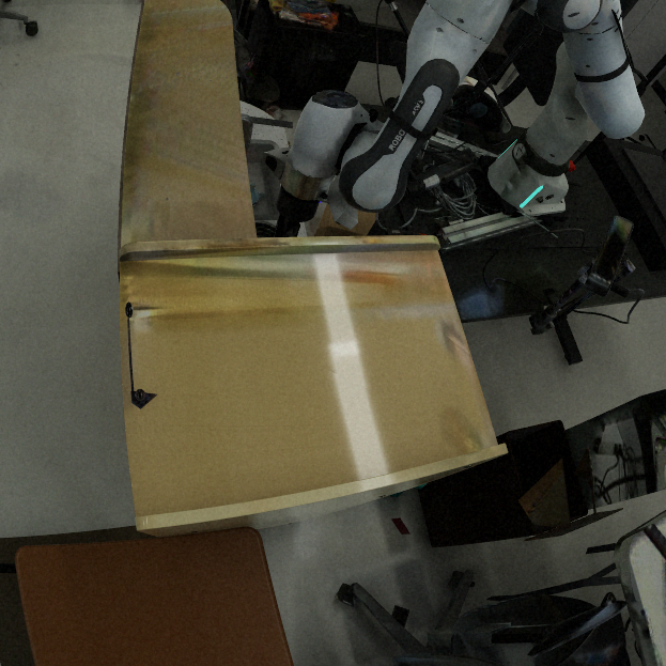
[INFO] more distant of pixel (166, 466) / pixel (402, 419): Pixel (402, 419).
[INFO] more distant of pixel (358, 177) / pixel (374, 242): Pixel (358, 177).
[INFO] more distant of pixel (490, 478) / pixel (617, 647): Pixel (490, 478).
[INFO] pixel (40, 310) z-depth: 1421 mm.
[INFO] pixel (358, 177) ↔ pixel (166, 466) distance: 468 mm.
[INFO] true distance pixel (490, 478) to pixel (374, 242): 835 mm.
